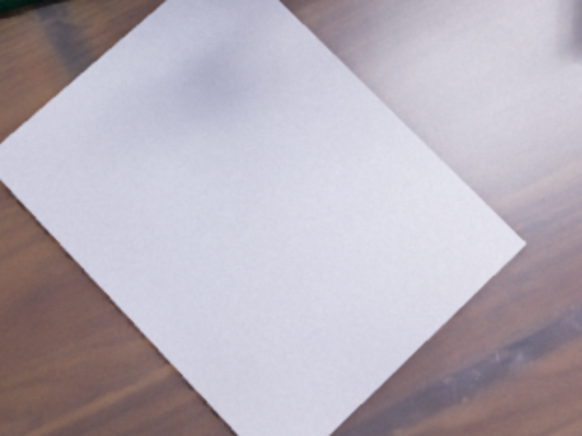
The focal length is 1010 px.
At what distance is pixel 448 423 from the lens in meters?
0.624

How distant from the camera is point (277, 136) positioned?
0.659 m

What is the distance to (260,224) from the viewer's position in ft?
2.116

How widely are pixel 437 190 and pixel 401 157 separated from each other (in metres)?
0.031

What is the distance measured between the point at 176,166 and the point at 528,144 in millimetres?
230

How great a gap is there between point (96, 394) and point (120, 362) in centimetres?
2.4

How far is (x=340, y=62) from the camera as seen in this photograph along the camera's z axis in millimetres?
673

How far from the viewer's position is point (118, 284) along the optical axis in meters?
0.632

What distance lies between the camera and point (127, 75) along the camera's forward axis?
66.4 cm

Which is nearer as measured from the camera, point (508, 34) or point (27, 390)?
point (27, 390)

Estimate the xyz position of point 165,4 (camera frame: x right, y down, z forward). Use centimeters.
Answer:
(-8.4, -14.2, 67.7)

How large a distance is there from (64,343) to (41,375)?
24 millimetres

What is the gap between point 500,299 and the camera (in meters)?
0.644

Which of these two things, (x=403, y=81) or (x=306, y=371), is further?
(x=403, y=81)

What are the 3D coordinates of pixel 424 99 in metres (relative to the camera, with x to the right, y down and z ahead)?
(0.087, -0.078, 0.673)

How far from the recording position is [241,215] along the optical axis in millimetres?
646

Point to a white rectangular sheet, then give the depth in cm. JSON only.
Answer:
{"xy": [235, 211], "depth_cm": 64.6}
